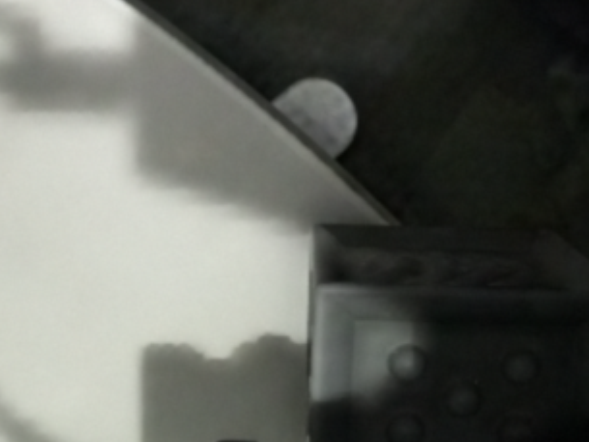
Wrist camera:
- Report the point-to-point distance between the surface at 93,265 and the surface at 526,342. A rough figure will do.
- 10 cm
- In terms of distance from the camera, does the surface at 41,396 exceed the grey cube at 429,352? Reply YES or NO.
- YES
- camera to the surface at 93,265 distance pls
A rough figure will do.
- 23 cm
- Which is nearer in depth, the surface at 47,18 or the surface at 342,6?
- the surface at 47,18
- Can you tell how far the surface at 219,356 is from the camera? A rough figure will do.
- 24 cm
